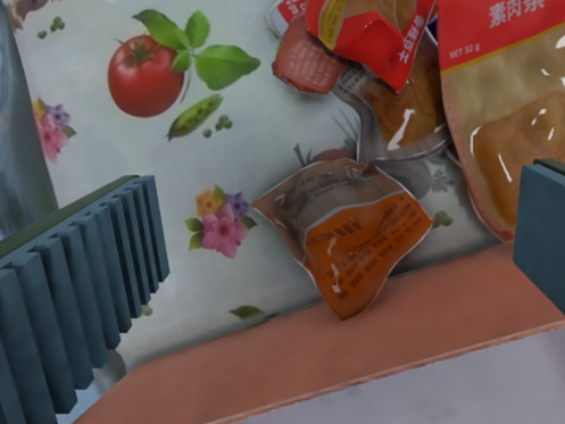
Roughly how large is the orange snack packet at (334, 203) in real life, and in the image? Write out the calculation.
Physical span: about 8.9 cm
Opposite edges: (305, 166), (389, 273)
Span in pixels = sqrt((389 - 305)^2 + (273 - 166)^2) = 136 px
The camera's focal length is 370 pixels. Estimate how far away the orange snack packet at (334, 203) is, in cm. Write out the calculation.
Depth = focal length * physical span / span in pixels = 370 * 8.9 / 136 = 24.2 cm
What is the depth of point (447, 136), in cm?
23.4
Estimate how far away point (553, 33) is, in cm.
21.3
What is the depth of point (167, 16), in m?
0.288
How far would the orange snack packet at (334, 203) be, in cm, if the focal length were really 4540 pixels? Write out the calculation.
Depth = focal length * physical span / span in pixels = 4540 * 8.9 / 136 = 297.1 cm
